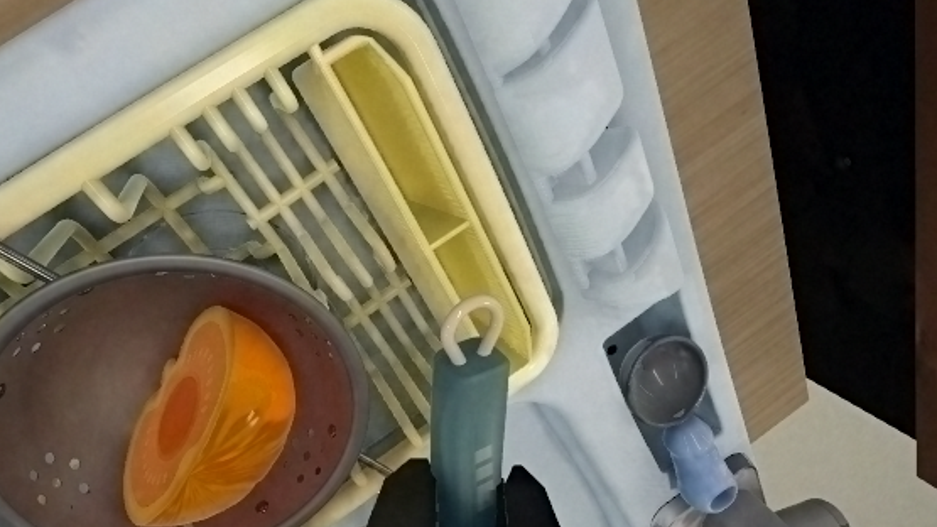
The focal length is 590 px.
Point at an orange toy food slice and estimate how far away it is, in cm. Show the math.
Location: (230, 404)
Endpoints: (161, 526), (263, 331)
Apparent size = sqrt((263 - 161)^2 + (526 - 331)^2) = 220 px
True size ≈ 5.6 cm
Depth = focal length * true size / apparent size = 590 * 5.6 / 220 = 15.0 cm
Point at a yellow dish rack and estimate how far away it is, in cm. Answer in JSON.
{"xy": [385, 124], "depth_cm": 17.1}
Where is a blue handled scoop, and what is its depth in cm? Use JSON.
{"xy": [666, 377], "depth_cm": 25.2}
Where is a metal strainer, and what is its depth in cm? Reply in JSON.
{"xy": [95, 355], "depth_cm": 16.8}
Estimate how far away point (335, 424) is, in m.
0.184
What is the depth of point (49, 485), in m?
0.163
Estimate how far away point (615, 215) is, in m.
0.172
